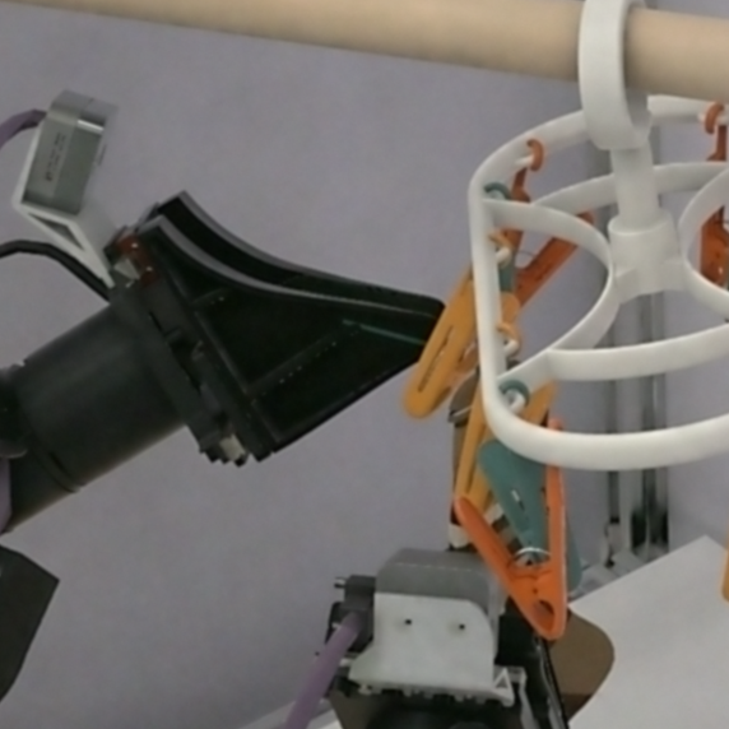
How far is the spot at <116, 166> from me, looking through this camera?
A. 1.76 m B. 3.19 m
A
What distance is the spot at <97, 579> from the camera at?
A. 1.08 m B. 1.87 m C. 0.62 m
B
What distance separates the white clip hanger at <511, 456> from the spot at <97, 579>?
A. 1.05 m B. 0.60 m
B
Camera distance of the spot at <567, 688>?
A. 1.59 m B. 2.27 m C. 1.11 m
A
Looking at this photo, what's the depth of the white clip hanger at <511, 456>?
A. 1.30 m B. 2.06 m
A
